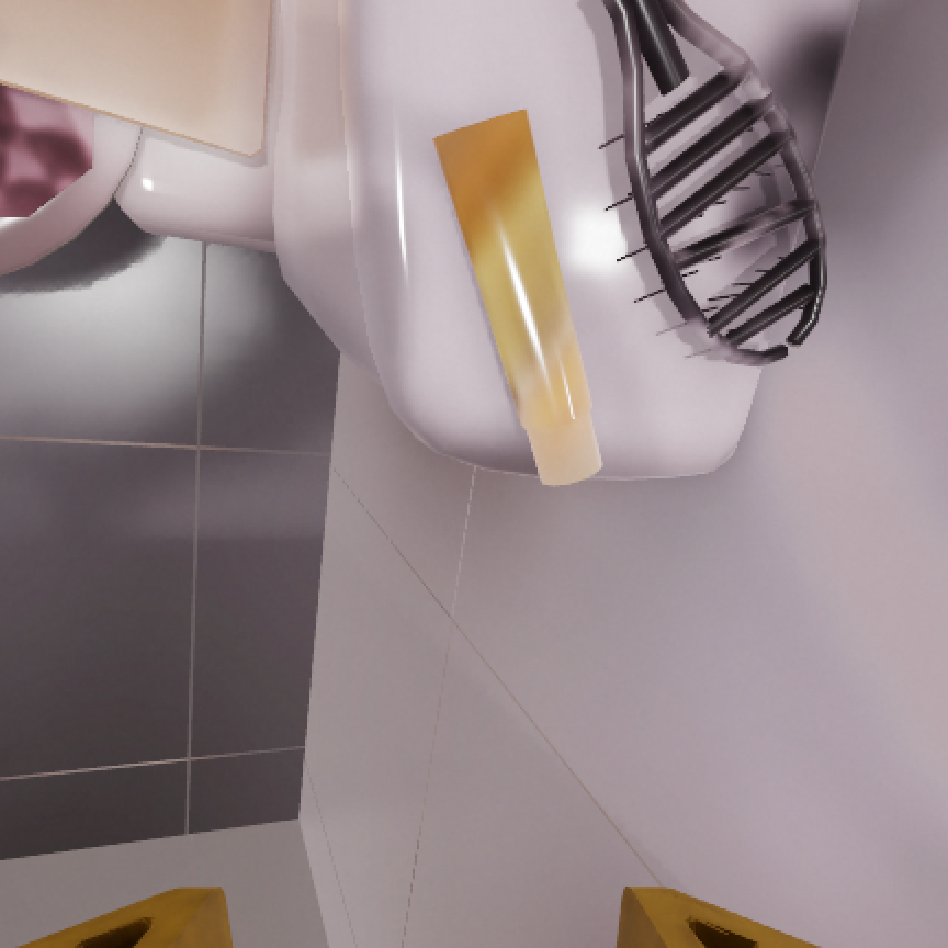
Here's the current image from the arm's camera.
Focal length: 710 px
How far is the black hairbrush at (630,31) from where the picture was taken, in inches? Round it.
7 inches
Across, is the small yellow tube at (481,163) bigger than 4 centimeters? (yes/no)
no
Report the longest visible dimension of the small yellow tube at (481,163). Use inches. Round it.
4 inches
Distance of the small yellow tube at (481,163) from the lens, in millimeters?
195 millimeters
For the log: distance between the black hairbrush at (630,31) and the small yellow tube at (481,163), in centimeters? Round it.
5 centimeters
